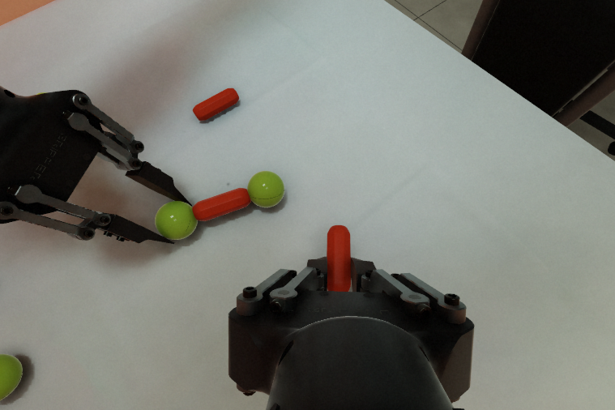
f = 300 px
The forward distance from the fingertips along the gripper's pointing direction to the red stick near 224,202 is four centimetres.
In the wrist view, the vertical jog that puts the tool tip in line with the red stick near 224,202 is four centimetres up.
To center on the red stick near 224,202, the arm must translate left.
